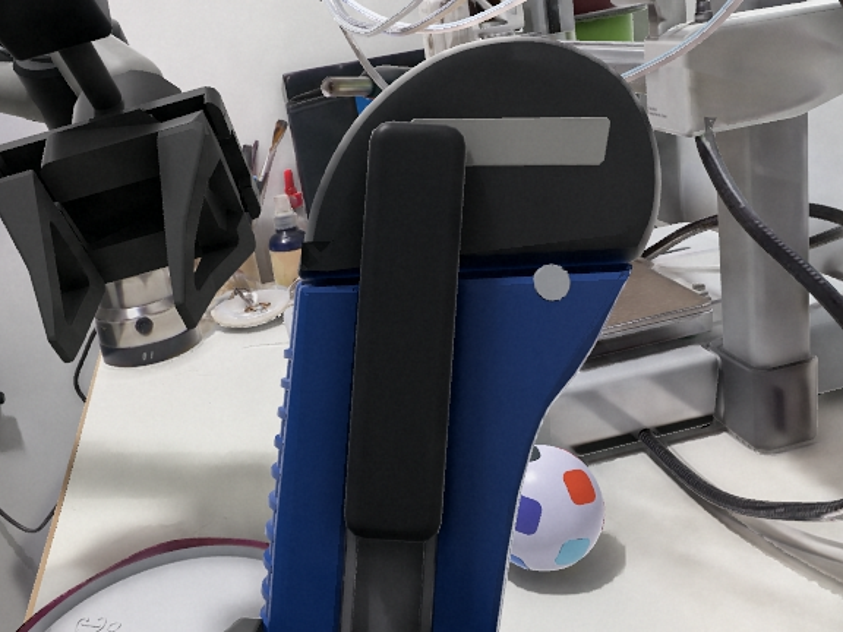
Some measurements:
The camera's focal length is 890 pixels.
In this picture, how far from the camera is the thick black cable at 818,286?
Answer:
~40.1 cm
Operator question: is the thick black cable at 818,286 to the gripper's left in this view? True or false?
Answer:
false
